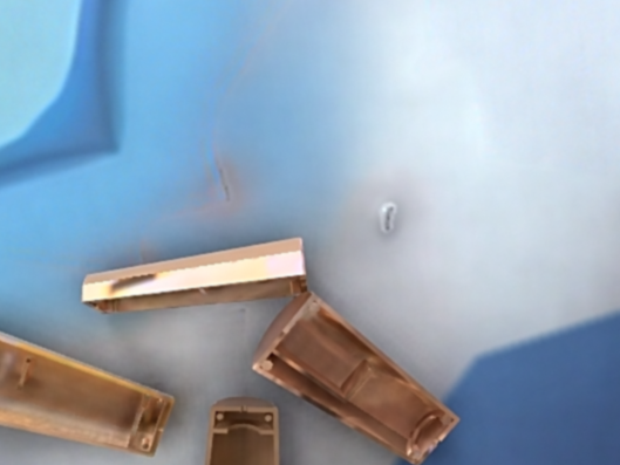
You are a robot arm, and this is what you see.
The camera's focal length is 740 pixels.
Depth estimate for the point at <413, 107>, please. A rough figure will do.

0.17 m

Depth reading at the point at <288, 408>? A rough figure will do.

0.18 m

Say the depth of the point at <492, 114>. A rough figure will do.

0.17 m

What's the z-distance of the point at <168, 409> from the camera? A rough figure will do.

0.17 m

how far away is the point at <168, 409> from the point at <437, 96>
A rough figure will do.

0.09 m

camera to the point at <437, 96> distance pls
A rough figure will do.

0.17 m

